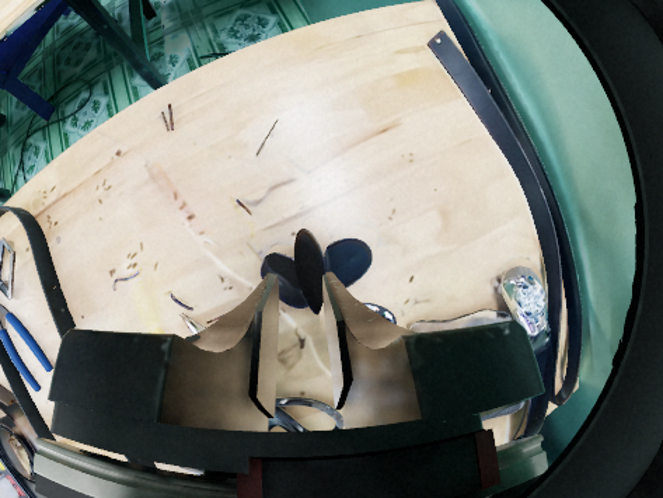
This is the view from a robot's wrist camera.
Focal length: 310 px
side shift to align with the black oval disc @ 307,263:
6 mm to the right
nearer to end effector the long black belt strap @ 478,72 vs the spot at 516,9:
The long black belt strap @ 478,72
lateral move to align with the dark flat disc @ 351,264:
37 mm to the right
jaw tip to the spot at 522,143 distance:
243 mm
